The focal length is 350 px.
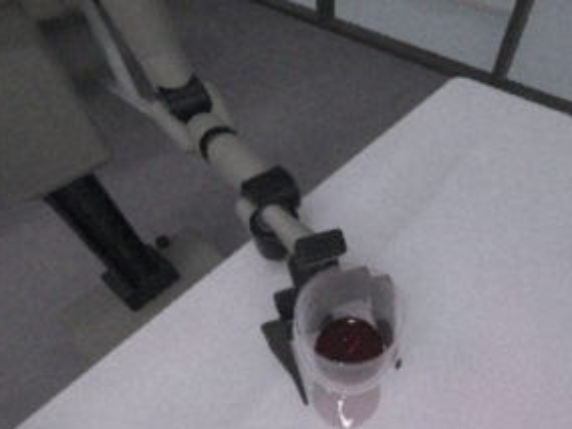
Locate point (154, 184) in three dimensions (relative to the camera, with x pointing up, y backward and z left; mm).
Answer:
(139, -1847, 574)

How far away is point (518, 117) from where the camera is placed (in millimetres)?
652

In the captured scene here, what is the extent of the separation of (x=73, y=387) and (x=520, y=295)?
52.7 centimetres

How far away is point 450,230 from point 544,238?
0.464 feet

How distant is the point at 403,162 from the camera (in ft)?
1.974

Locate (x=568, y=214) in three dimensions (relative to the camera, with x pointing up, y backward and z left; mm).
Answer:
(1, -475, -448)

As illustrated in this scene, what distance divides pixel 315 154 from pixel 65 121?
4.306 feet

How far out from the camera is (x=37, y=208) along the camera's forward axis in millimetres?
1823

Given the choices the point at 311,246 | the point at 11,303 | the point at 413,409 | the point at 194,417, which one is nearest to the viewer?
the point at 311,246

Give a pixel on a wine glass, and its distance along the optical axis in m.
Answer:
(341,325), 0.299 m

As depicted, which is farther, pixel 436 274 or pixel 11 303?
pixel 11 303

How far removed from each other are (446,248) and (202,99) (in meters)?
0.457

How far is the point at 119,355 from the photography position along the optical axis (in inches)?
17.45

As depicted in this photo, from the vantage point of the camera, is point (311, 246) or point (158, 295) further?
point (158, 295)

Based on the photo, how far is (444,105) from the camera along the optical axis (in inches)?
27.77

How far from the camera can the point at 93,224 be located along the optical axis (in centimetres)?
95.3

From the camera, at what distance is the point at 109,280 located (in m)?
1.155

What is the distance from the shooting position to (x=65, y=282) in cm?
152.3
